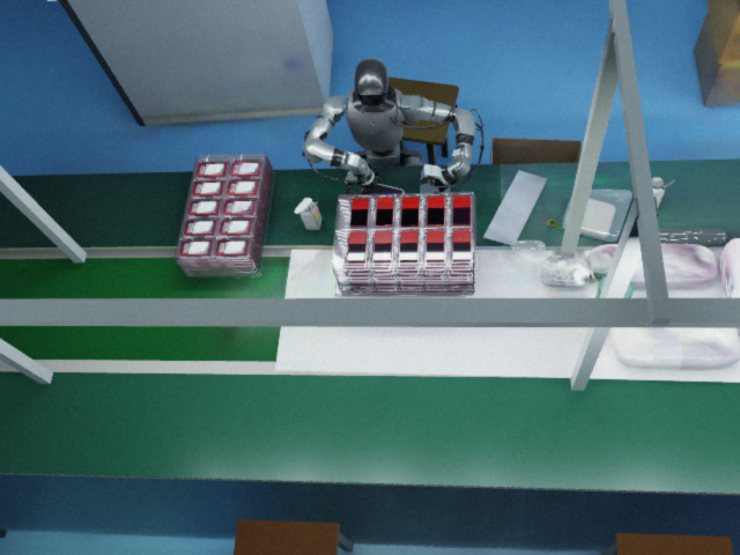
From the camera, how far is the grey metal post @ (575, 214), in m? Digits only. -> 2.23
Is the camera closer to the spot at pixel (280, 207) than to the spot at pixel (537, 413)? Return a boolean. -> false
Which sits closer to the camera, the spot at pixel (139, 236) or the spot at pixel (359, 220), in this frame? -> spot at pixel (359, 220)
The spot at pixel (350, 119) closer than 1.4 m to the lens? Return a boolean. -> false
Who's closer to the camera, the spot at pixel (672, 76) or the spot at pixel (443, 347)? -> spot at pixel (443, 347)
What's the distance between the spot at pixel (537, 413) and the grey metal post @ (575, 214), in m? Digits only. -> 0.64
